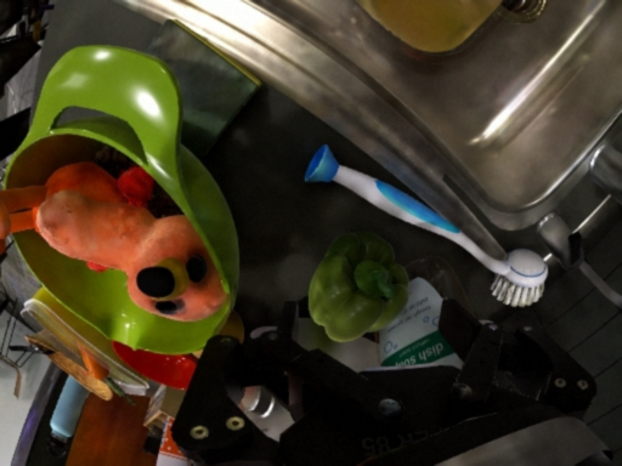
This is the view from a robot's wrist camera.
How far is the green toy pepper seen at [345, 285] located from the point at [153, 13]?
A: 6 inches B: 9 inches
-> B
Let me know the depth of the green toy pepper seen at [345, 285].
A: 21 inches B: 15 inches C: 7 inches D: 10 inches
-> C
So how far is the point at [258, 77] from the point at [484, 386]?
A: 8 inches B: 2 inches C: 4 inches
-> A
